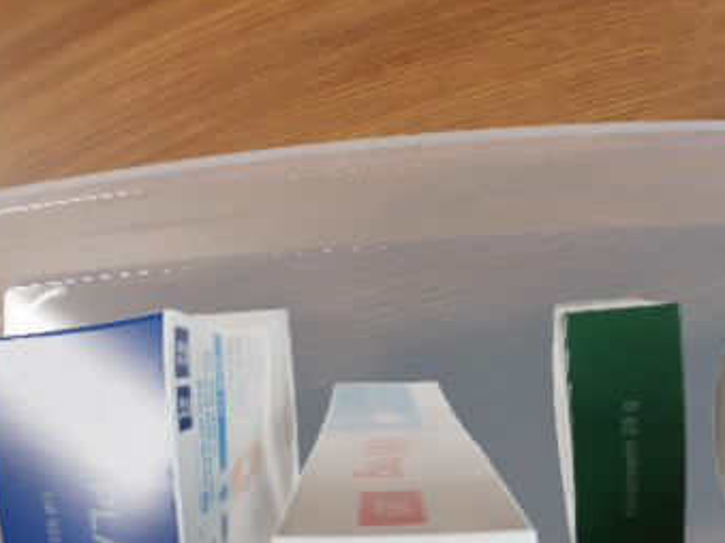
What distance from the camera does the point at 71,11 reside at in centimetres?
22.4

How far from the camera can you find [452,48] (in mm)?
208

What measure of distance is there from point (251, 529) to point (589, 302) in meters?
0.111

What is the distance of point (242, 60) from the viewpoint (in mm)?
215

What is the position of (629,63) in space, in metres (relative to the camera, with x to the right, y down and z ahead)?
(0.081, -0.064, 0.201)

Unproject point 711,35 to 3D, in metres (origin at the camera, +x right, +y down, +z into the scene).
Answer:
(0.109, -0.076, 0.198)

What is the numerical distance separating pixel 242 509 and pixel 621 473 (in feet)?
0.265

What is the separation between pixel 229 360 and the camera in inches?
5.33

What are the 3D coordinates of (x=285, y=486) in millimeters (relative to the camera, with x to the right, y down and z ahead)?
(-20, 57, 183)

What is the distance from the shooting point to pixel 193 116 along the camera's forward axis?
21.7 cm

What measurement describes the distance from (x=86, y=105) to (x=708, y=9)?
20.4 centimetres

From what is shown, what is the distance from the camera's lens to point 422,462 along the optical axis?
0.094m

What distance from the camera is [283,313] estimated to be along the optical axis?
8.04 inches

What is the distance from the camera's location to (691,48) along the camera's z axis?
0.199 m

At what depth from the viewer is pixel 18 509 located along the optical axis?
0.110 meters
